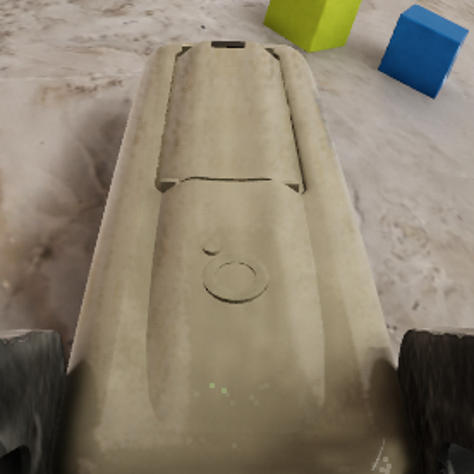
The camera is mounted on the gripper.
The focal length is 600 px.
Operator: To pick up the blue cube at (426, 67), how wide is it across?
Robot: About 3.0 cm
